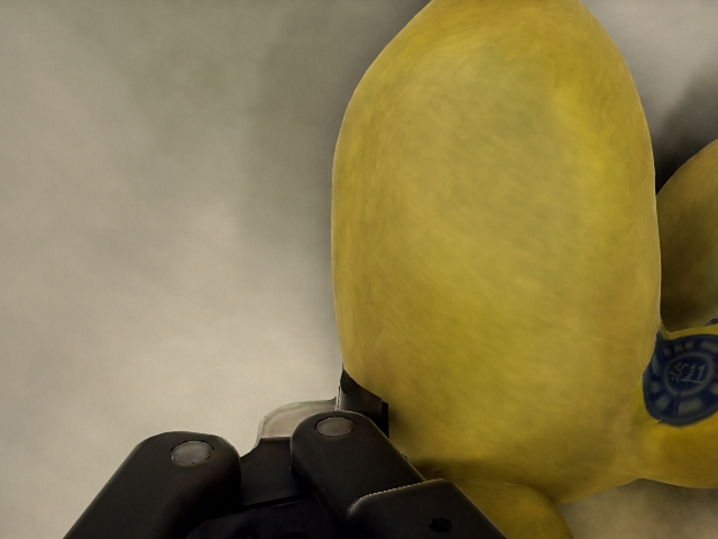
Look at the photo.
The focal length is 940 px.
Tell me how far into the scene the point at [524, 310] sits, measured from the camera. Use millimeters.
~119 mm
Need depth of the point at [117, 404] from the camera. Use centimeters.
~19.0 cm
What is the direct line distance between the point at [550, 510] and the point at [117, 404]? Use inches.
~3.8 in
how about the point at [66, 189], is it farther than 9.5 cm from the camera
yes
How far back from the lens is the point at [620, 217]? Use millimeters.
~122 mm
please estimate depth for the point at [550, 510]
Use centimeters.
~13.0 cm
